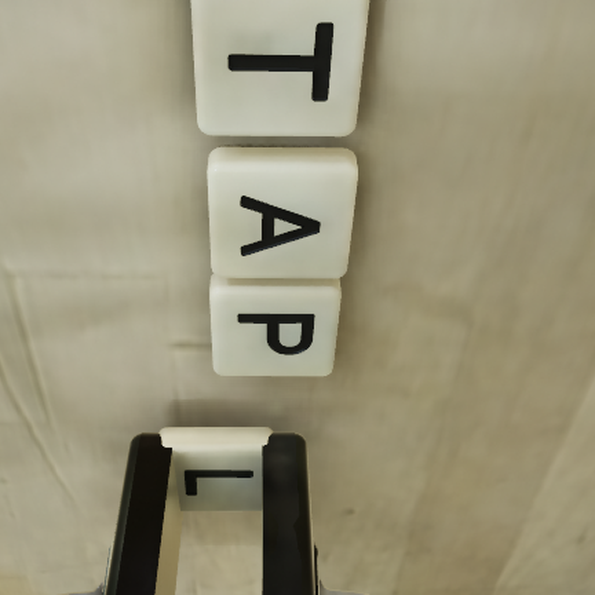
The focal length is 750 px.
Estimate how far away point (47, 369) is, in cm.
12.5
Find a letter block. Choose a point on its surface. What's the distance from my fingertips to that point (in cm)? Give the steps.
Where the fingertips would meet: pixel (218, 469), depth ≈ 13.0 cm
Letter block: pixel (298, 229), depth ≈ 9.9 cm
Ahead = object depth − fingertip depth = 9.9 − 13.0 = -3.1 cm
Right of the fingertips ≈ 1.2 cm
Down from the fingertips ≈ -3.9 cm
Distance = √(ahead² + right² + down²) = √((-3.1)² + 1.2² + (-3.9)²) = 5.1 cm
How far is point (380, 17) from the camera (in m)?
0.085
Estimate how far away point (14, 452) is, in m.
0.140
